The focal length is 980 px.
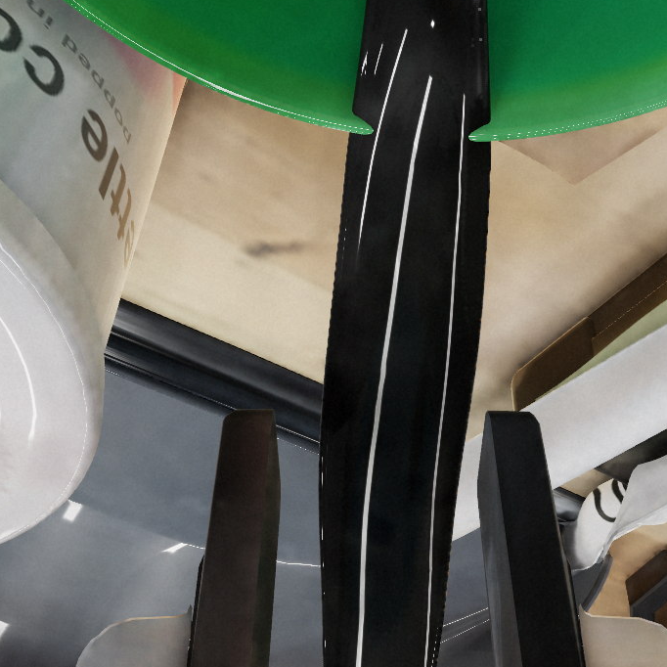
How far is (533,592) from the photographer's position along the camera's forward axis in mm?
106

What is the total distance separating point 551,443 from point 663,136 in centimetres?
6.5

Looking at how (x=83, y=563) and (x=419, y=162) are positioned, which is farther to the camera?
(x=83, y=563)

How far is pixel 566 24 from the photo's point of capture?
0.384ft

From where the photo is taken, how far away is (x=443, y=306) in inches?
4.99

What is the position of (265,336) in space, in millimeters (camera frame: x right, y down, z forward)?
(-15, 1, 222)

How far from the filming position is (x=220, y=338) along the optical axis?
0.731 ft

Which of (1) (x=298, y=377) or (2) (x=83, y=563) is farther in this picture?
(2) (x=83, y=563)

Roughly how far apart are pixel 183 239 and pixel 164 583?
12.3cm

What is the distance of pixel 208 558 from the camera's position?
110mm

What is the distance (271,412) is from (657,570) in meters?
0.189

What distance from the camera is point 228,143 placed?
0.184m

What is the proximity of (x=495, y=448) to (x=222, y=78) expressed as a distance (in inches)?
2.15

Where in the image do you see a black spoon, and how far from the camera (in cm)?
[373,659], 16.0 cm

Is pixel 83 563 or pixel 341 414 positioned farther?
pixel 83 563

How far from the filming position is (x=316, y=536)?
0.261 metres

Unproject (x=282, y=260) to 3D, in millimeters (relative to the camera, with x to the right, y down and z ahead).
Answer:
(-11, -15, 205)

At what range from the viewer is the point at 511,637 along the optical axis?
4.23 inches
